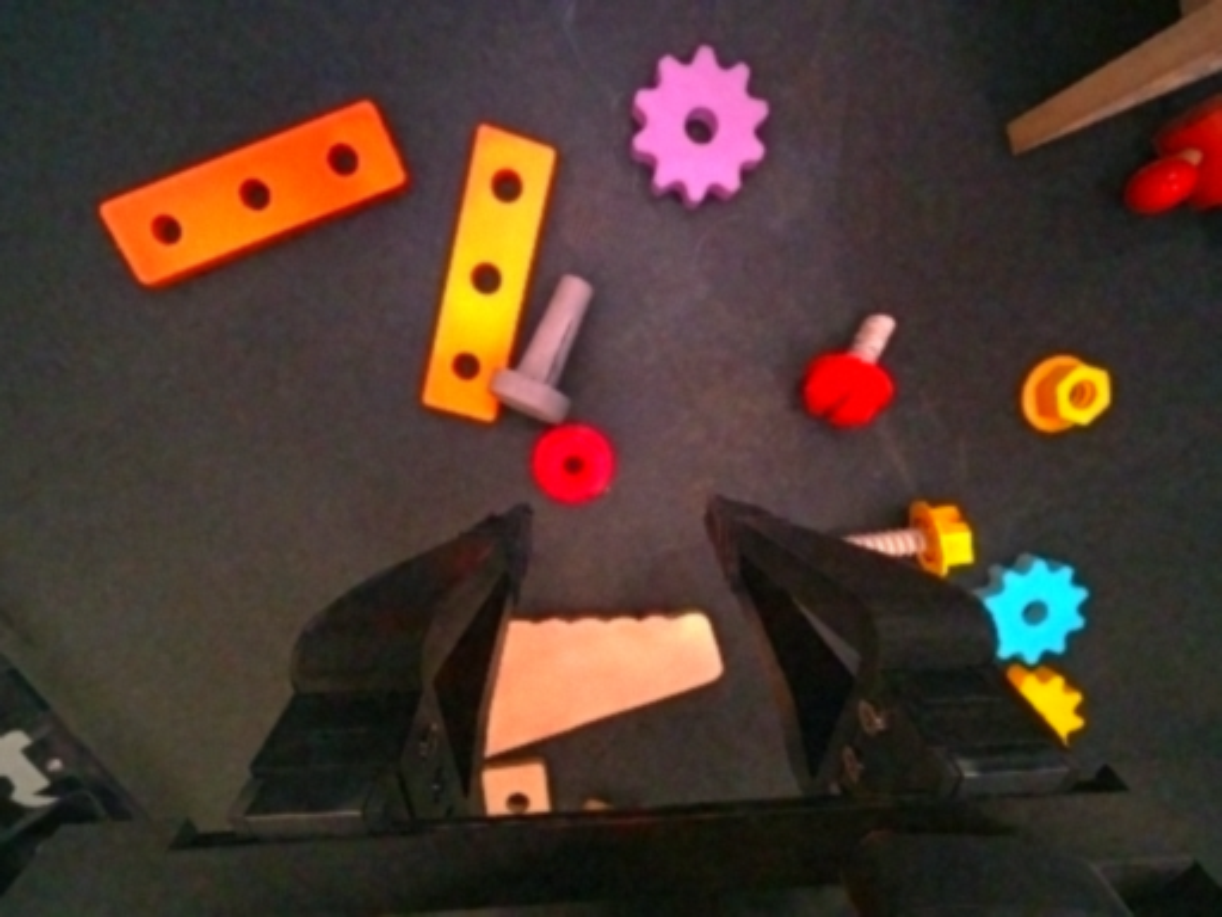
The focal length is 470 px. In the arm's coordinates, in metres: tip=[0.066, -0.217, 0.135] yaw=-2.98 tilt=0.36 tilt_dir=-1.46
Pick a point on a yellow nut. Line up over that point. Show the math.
Yellow nut: at (1051, 407)
Going straight down, the gripper lands at: (609, 471)
Gap right in the image: about 0.197 m
Gap up in the image: about 0.027 m
Image right, in the arm's axes = (cos(yaw), sin(yaw)) = (cos(-2.98), sin(-2.98)) = (-0.987, -0.161)
Image up, in the arm's axes = (-sin(yaw), cos(yaw)) = (0.161, -0.987)
Move = gap right * image right + gap up * image up = 0.197 * (-0.987, -0.161) + 0.027 * (0.161, -0.987) = (-0.190, -0.058) m
Goal = tip + move = (0.066, -0.217) + (-0.190, -0.058) = (-0.124, -0.275) m
Distance to move = sqrt((-0.190)^2 + (-0.058)^2) = 0.199 m
Lined up before moving (within 0.02 m)? 0.199 >= 0.02, so no
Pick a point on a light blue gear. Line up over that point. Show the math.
Light blue gear: at (1013, 581)
Going straight down, the gripper lands at: (609, 471)
Gap right in the image: about 0.191 m
Gap up in the image: about -0.055 m
Image right, in the arm's axes = (cos(yaw), sin(yaw)) = (cos(-2.98), sin(-2.98)) = (-0.987, -0.161)
Image up, in the arm's axes = (-sin(yaw), cos(yaw)) = (0.161, -0.987)
Move = gap right * image right + gap up * image up = 0.191 * (-0.987, -0.161) + (-0.055) * (0.161, -0.987) = (-0.197, 0.024) m
Goal = tip + move = (0.066, -0.217) + (-0.197, 0.024) = (-0.131, -0.193) m
Distance to move = sqrt((-0.197)^2 + 0.024^2) = 0.198 m
Lined up before moving (within 0.02 m)? 0.198 >= 0.02, so no
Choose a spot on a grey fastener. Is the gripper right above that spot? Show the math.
Grey fastener: at (554, 345)
Going straight down, the gripper lands at: (609, 471)
Gap right in the image: about -0.022 m
Gap up in the image: about 0.053 m
Image right, in the arm's axes = (cos(yaw), sin(yaw)) = (cos(-2.98), sin(-2.98)) = (-0.987, -0.161)
Image up, in the arm's axes = (-sin(yaw), cos(yaw)) = (0.161, -0.987)
Move = gap right * image right + gap up * image up = -0.022 * (-0.987, -0.161) + 0.053 * (0.161, -0.987) = (0.030, -0.049) m
Goal = tip + move = (0.066, -0.217) + (0.030, -0.049) = (0.096, -0.266) m
Distance to move = sqrt(0.030^2 + (-0.049)^2) = 0.057 m
Lined up (within 0.02 m)? 0.057 >= 0.02, so no
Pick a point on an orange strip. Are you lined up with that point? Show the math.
Orange strip: at (215, 201)
Going straight down, the gripper lands at: (609, 471)
Gap right in the image: about -0.149 m
Gap up in the image: about 0.107 m
Image right, in the arm's axes = (cos(yaw), sin(yaw)) = (cos(-2.98), sin(-2.98)) = (-0.987, -0.161)
Image up, in the arm's axes = (-sin(yaw), cos(yaw)) = (0.161, -0.987)
Move = gap right * image right + gap up * image up = -0.149 * (-0.987, -0.161) + 0.107 * (0.161, -0.987) = (0.164, -0.082) m
Goal = tip + move = (0.066, -0.217) + (0.164, -0.082) = (0.230, -0.299) m
Distance to move = sqrt(0.164^2 + (-0.082)^2) = 0.183 m
Lined up (within 0.02 m)? 0.183 >= 0.02, so no
